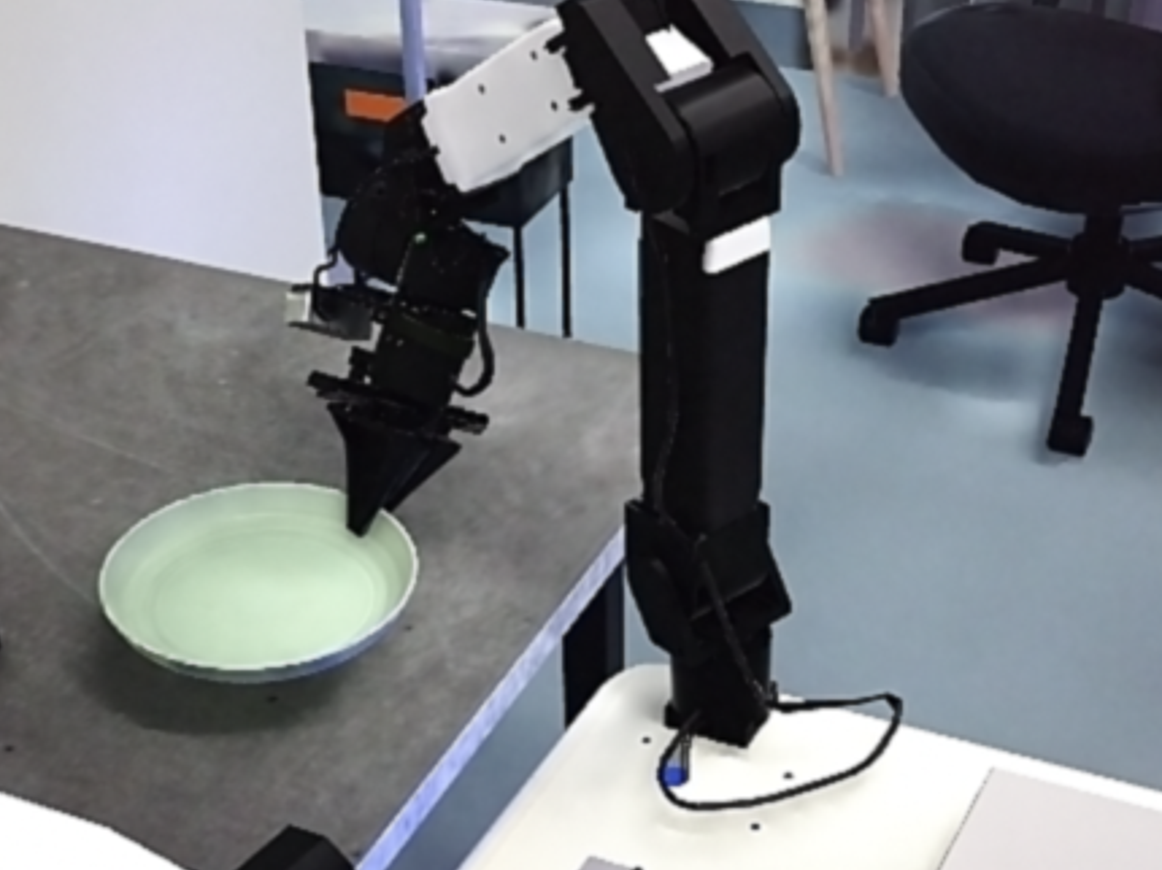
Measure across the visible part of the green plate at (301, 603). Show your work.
Physical size ≈ 19.6 cm
Opposite edges: (99, 583), (416, 583)
Size in pixels = 416 - 99 = 317 px
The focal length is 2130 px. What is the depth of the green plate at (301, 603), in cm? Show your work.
Depth = focal length × physical size / size in pixels = 2130 × 19.6 / 317 = 131.7 cm
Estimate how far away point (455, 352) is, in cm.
132.7
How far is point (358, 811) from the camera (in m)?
1.250
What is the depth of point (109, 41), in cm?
210.0
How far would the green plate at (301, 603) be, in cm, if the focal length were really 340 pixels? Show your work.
Depth = focal length × physical size / size in pixels = 340 × 19.6 / 317 = 21.0 cm
